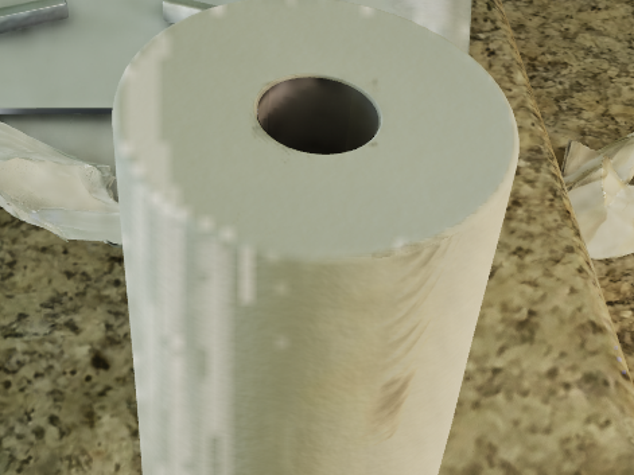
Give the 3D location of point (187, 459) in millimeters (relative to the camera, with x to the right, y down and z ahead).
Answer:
(-49, 85, 467)

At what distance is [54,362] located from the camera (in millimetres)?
672

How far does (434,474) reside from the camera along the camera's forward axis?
20.12 inches

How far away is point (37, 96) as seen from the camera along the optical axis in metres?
0.791

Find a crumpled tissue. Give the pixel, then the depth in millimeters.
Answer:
(607, 172), 937 millimeters

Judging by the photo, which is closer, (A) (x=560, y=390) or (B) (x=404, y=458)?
(B) (x=404, y=458)

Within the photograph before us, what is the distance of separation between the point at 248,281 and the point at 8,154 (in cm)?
35.8

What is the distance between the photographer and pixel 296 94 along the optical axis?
42.1cm

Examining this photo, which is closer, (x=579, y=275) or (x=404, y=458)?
(x=404, y=458)

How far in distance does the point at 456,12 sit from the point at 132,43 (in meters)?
0.238

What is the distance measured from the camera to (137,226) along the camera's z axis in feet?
1.297

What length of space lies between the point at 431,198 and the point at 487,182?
0.020 meters

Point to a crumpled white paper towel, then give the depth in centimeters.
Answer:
[16,160], 68.7 centimeters

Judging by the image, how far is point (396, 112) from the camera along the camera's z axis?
406 millimetres

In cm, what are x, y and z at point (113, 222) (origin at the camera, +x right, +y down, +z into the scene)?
(-11.5, -0.8, 69.8)

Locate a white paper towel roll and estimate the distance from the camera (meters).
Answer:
(354, 172), 0.385 meters

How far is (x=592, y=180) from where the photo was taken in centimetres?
93.2

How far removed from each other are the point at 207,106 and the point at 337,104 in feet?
0.158

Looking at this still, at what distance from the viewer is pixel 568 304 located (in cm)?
72.0
